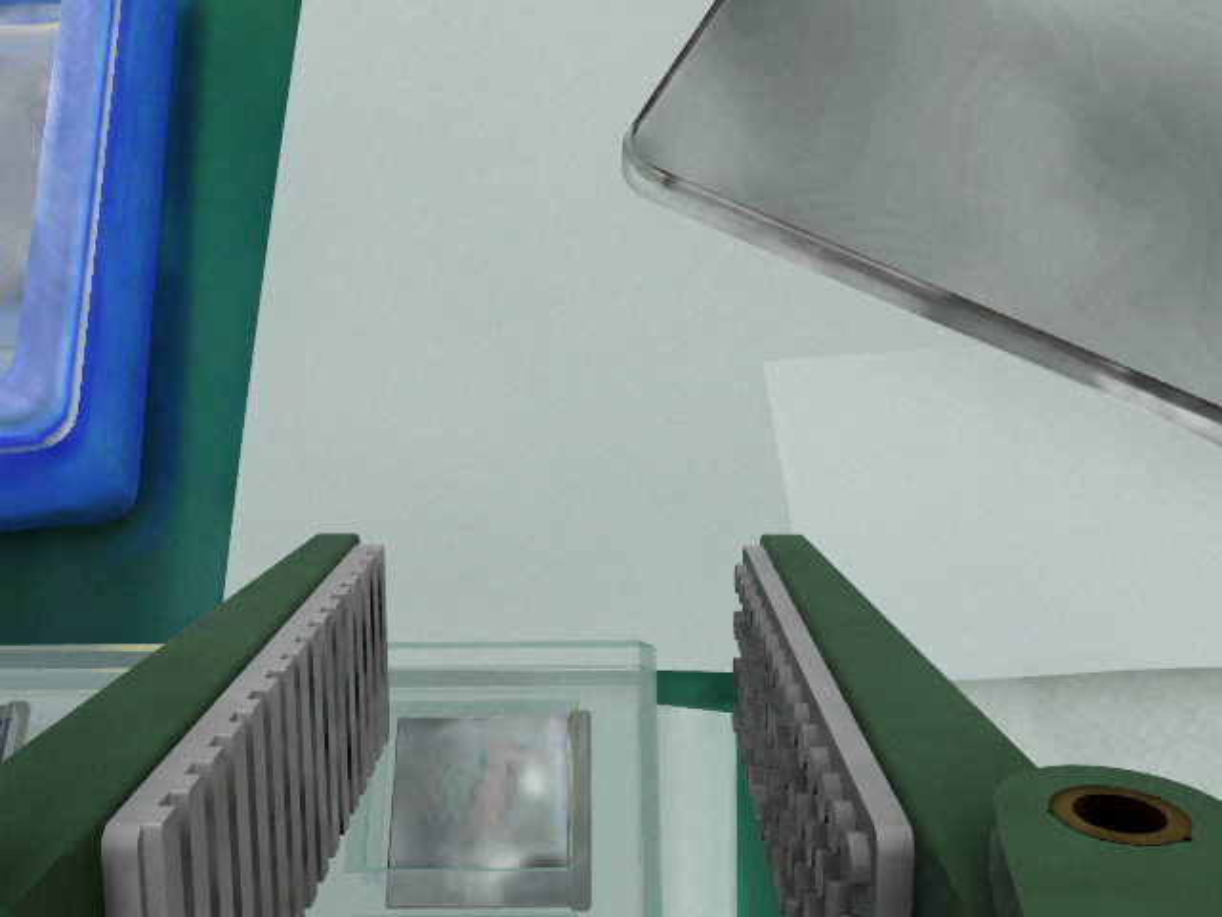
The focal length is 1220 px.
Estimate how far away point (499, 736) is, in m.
0.174
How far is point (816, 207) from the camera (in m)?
0.241
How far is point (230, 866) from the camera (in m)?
0.078
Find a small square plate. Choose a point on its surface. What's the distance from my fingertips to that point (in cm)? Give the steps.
Where the fingertips would meet: at (559, 643), depth ≈ 13.2 cm
Small square plate: at (518, 784), depth ≈ 17.1 cm
Ahead = object depth − fingertip depth = 17.1 − 13.2 = 3.9 cm
Right of the fingertips ≈ -0.7 cm
Down from the fingertips ≈ 2.6 cm
Distance = √(ahead² + right² + down²) = √(3.9² + (-0.7)² + 2.6²) = 4.7 cm
